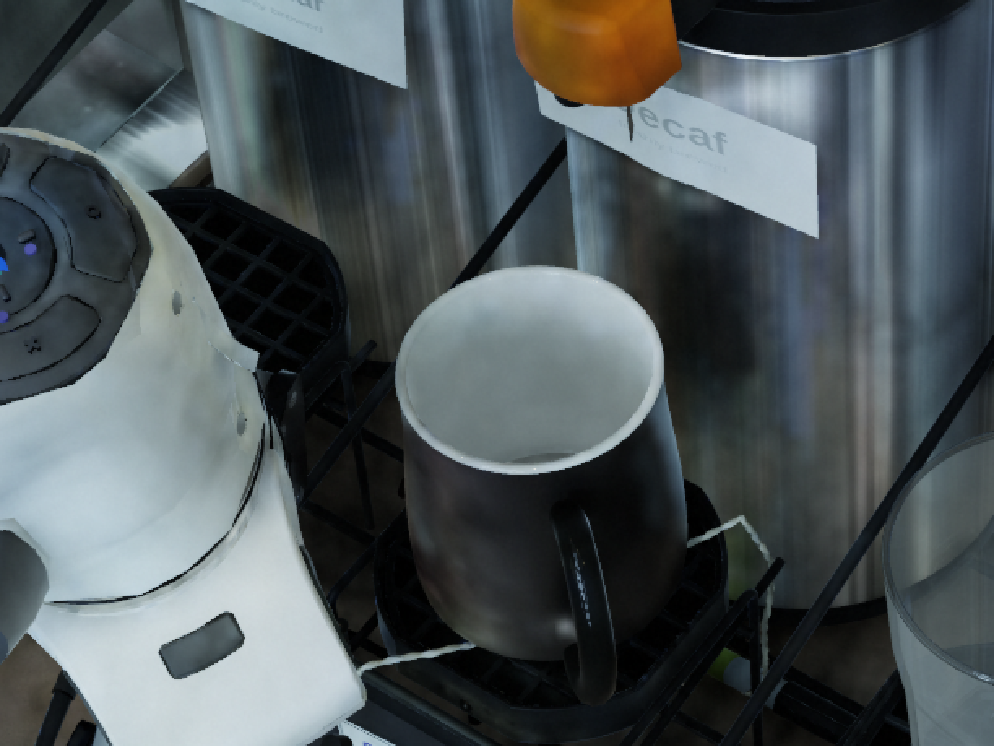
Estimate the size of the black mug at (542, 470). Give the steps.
Real size ≈ 12.3 cm
Edges: (522, 266), (561, 659)
Size in pixels = √((561 − 522)² + (659 − 266)²) = 395 px
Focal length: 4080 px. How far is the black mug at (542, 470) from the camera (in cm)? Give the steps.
Depth = focal length × real size / size in pixels = 4080 × 12.3 / 395 = 127.0 cm
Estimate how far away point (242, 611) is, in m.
1.028
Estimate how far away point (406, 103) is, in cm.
136.8
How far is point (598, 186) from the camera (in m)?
1.278
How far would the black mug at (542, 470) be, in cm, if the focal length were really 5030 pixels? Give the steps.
Depth = focal length × real size / size in pixels = 5030 × 12.3 / 395 = 156.6 cm
